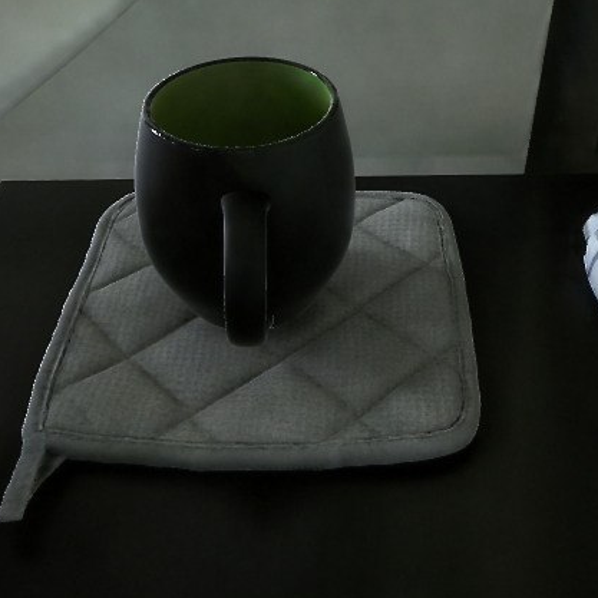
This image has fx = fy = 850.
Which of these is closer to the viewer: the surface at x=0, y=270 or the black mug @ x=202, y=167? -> the black mug @ x=202, y=167
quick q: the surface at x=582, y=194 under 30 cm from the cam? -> no
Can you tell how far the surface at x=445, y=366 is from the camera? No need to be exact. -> around 40 cm
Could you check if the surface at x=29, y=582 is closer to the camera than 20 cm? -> no
